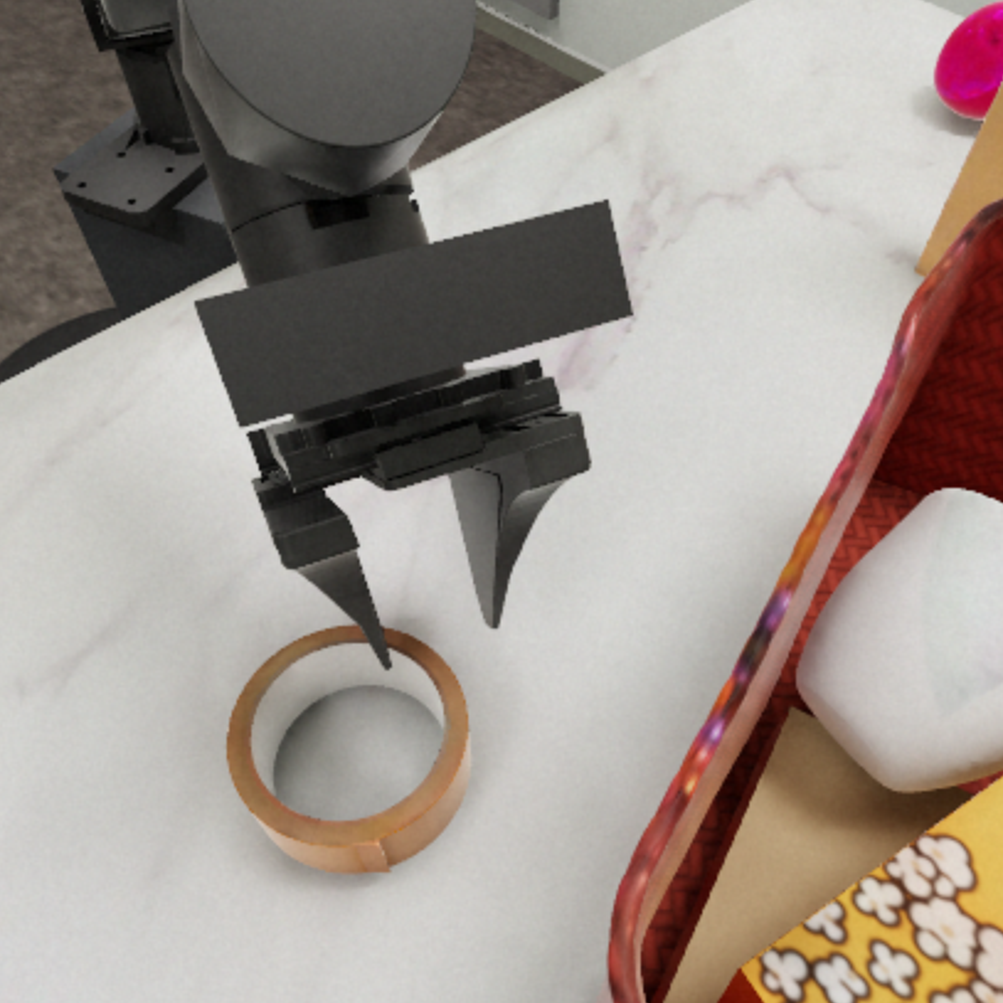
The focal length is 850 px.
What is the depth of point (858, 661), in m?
0.284
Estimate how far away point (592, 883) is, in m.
0.348
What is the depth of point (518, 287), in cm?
18.4
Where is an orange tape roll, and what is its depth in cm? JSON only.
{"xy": [328, 669], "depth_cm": 37.1}
